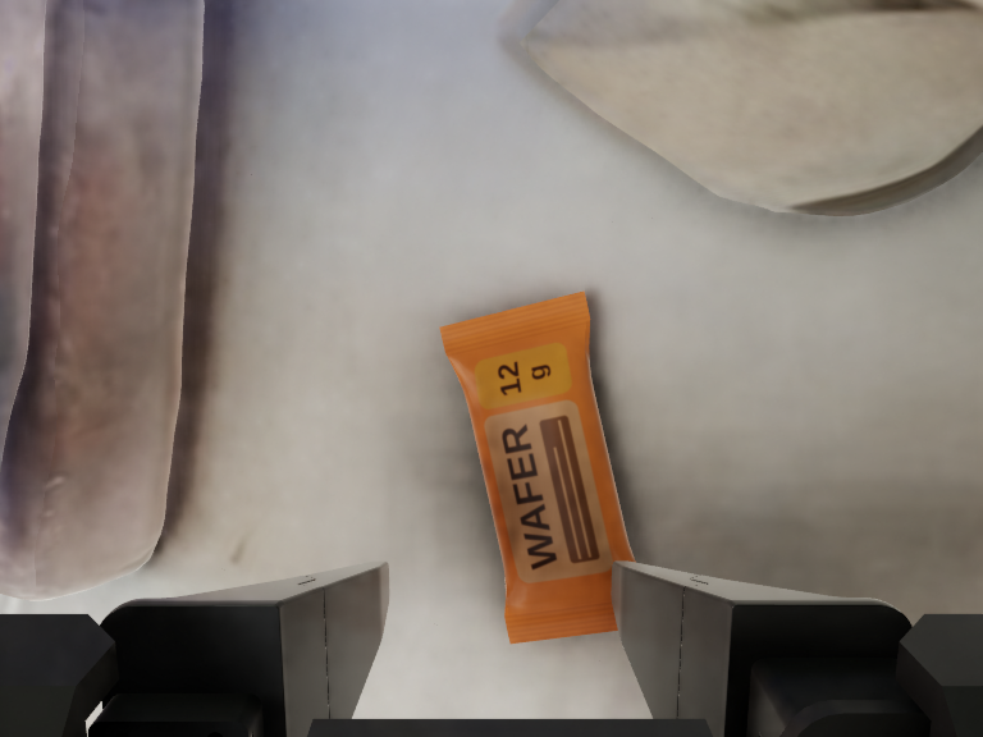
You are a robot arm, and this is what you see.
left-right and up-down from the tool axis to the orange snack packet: Right 17 mm and up 10 mm.
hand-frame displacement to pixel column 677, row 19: Right 44 mm, up 135 mm and forward 24 mm.
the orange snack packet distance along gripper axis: 22 mm.
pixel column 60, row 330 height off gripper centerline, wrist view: Up 57 mm.
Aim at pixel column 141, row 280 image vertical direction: Up.
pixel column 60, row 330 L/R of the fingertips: Left.
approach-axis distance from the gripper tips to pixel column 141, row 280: 49 mm.
